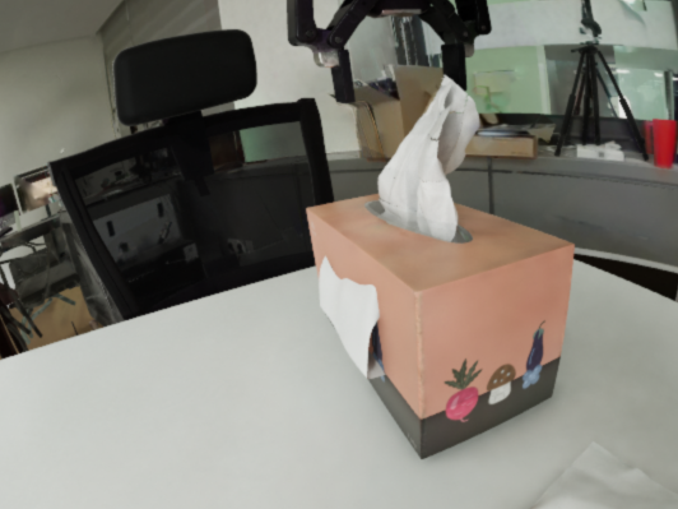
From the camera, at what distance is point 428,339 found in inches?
7.37

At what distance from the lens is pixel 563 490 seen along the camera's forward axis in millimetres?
162

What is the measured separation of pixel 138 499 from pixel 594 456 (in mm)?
310

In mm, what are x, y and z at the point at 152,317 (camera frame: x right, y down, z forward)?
(-263, 84, 489)

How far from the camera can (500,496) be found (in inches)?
6.97

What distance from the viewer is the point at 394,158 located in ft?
0.990

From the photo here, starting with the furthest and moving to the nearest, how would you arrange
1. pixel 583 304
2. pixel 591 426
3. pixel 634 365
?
1. pixel 583 304
2. pixel 634 365
3. pixel 591 426

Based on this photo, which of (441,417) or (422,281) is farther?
(441,417)

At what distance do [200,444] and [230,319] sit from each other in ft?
0.681

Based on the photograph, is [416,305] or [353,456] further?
[353,456]

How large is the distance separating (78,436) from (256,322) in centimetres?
23.7

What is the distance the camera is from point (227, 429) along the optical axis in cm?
26.8

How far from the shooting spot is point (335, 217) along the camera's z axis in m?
0.330

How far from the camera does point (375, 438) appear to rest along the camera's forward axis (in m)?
0.243

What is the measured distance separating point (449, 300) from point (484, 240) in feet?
0.205

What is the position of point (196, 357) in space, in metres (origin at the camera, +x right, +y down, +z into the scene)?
(-0.150, 0.107, 0.374)

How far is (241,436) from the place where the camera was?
25.9 cm

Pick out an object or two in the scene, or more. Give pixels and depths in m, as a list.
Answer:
- pink tissue box (486,336): 0.200 m
- white tissue (412,163): 0.280 m
